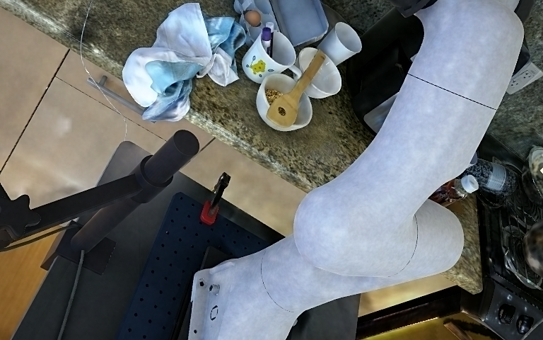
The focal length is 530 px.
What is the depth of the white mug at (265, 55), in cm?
115.2
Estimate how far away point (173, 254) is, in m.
0.909
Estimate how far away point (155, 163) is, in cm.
61.2
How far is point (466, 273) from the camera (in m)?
1.349
